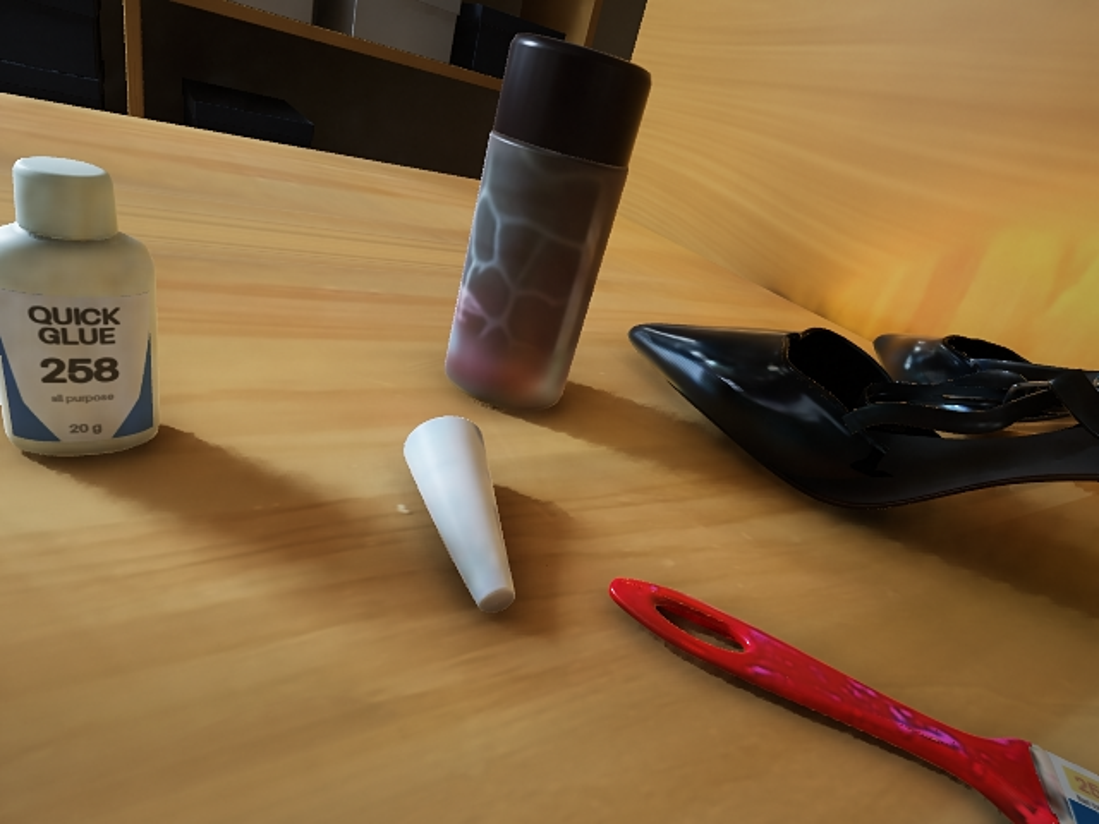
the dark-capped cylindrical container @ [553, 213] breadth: 47 mm.
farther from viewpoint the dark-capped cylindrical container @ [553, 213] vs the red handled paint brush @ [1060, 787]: The dark-capped cylindrical container.
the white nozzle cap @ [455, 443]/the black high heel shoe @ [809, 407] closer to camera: The white nozzle cap.
